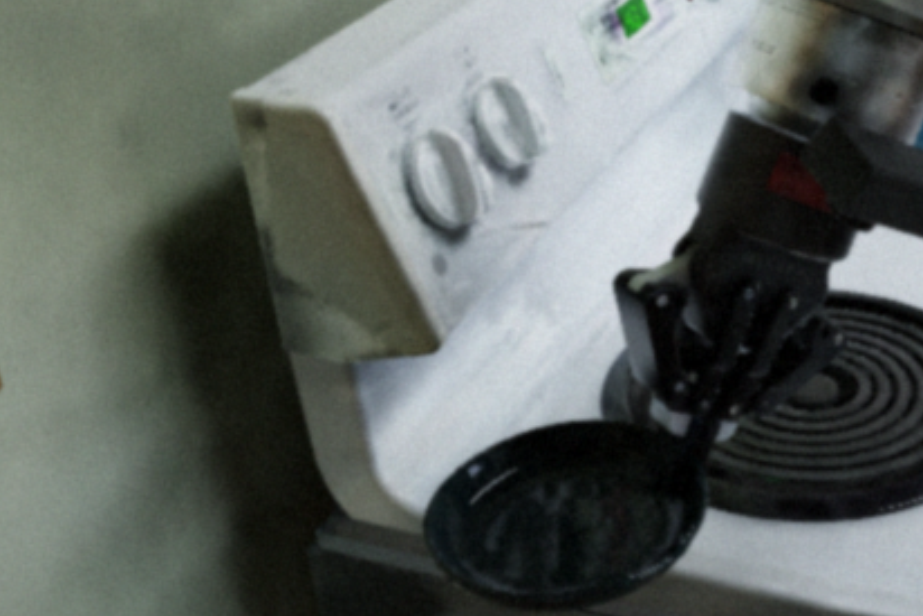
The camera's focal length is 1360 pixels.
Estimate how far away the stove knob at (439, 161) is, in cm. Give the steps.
True size ~ 5.3 cm
Opposite edges: (423, 128), (470, 221)
Apparent size = sqrt((470 - 423)**2 + (221 - 128)**2) = 104 px
Distance = focal length * true size / apparent size = 1360 * 5.3 / 104 = 69.3 cm
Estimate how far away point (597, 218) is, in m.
0.99
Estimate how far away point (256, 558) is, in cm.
86.1
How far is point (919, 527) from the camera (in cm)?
71.3
